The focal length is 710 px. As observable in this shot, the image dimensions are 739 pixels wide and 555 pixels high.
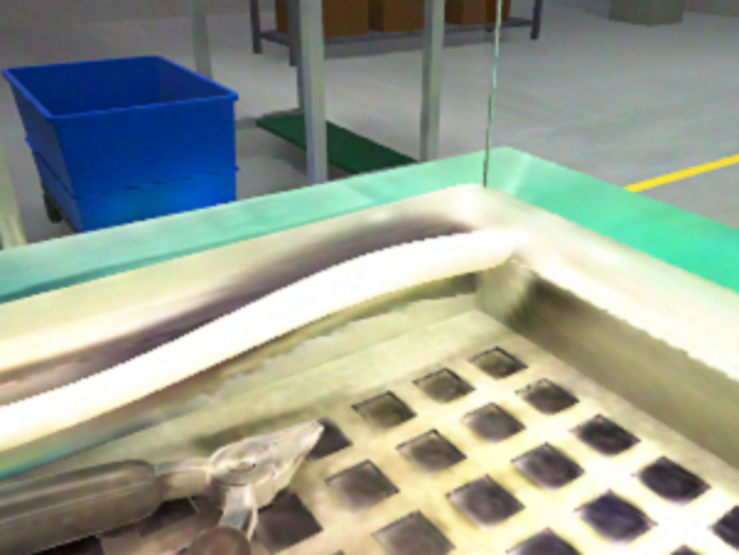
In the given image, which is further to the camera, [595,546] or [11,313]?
[11,313]

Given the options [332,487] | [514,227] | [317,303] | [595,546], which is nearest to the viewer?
[595,546]

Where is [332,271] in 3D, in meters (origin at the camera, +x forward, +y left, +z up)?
(0.173, 0.009, 0.001)

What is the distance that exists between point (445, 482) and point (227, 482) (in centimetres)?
4.3

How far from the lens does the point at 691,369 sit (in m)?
0.15

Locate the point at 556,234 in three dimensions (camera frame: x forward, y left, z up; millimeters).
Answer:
(199, -53, 12)

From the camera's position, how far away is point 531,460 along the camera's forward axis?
152mm

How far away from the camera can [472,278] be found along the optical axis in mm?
207

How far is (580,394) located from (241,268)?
0.295ft

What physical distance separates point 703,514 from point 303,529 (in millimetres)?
77

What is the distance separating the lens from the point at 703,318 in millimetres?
161

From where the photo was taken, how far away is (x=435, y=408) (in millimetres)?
162

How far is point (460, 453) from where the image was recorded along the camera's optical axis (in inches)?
5.89

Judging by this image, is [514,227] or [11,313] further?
[514,227]

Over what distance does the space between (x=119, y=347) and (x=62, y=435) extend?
0.074ft

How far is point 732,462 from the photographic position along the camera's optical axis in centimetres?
14.4

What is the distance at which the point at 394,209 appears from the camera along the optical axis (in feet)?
0.69

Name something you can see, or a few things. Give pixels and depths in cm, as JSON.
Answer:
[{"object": "long white strip", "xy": [195, 354], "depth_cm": 15.0}]
